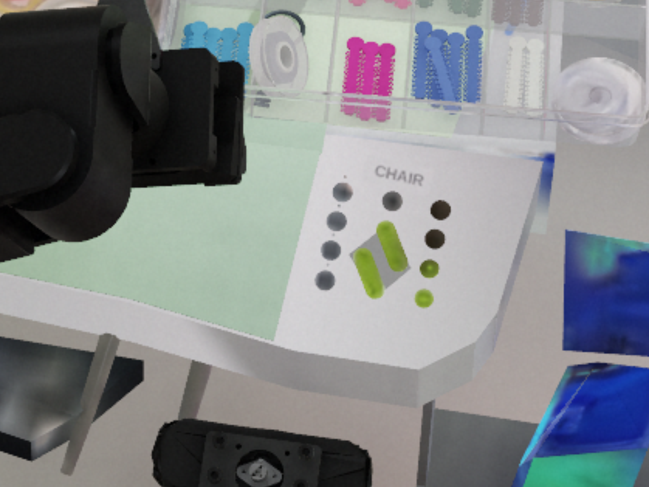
What is the depth value of the spot at (x=11, y=373)?
=> about 7.2 ft
Compute the depth of the spot at (x=620, y=466) in camera coordinates.
=> about 7.2 ft
Between the spot at (x=61, y=123) and the clear spool @ (x=268, y=45), which is nearer the lens?
=> the spot at (x=61, y=123)
